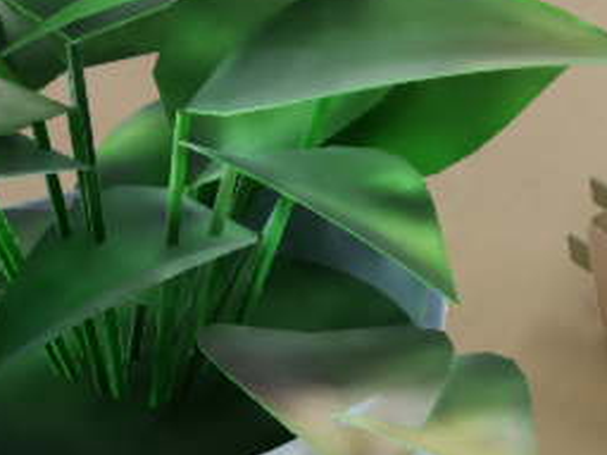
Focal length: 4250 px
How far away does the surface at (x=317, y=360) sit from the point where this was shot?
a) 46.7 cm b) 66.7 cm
b) 66.7 cm
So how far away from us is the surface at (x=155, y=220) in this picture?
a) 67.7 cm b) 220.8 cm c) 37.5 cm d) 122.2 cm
a) 67.7 cm
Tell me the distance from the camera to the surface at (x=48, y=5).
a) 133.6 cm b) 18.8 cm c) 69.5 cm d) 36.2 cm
c) 69.5 cm
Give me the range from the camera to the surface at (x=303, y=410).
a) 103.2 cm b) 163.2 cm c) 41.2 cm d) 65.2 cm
d) 65.2 cm
